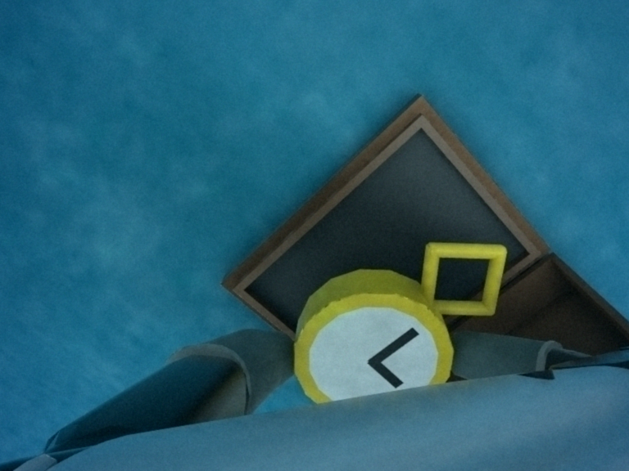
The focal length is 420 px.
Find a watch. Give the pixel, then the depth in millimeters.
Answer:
[390, 324], 115 millimeters

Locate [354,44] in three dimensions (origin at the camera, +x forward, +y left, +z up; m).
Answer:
(0.136, -0.013, 0.062)

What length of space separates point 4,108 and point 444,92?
0.15 metres

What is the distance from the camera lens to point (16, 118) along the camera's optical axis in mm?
152

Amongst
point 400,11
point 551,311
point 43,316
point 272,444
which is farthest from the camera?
point 43,316

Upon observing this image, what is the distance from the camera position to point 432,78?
0.14 meters

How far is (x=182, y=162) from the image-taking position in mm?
155

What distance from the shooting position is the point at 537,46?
0.435 feet

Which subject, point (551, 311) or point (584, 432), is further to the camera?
point (551, 311)

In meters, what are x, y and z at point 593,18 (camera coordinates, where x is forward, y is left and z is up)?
(0.128, -0.090, 0.070)

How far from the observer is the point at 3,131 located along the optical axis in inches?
6.08

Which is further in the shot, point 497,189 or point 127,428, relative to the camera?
point 497,189

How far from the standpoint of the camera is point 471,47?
5.28 inches

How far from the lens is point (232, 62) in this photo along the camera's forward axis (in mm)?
141

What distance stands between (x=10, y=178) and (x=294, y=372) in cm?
12.6

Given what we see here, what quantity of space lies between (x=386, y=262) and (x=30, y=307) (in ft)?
0.48

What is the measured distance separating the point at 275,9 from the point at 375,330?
0.10m

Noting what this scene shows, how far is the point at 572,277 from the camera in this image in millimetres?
137
